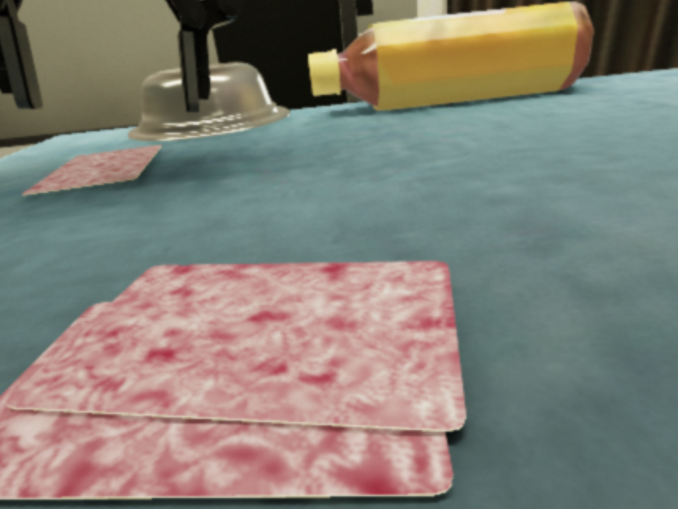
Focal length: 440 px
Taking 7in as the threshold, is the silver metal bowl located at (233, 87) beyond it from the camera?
yes

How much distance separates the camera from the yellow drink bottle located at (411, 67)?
12.7in

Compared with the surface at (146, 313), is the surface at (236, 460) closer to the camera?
yes

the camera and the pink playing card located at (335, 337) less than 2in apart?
no

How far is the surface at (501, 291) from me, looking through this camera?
4.2in

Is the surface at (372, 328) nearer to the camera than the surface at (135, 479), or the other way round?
the surface at (135, 479)

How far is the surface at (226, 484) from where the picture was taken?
2.5in

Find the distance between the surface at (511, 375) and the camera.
3.2in

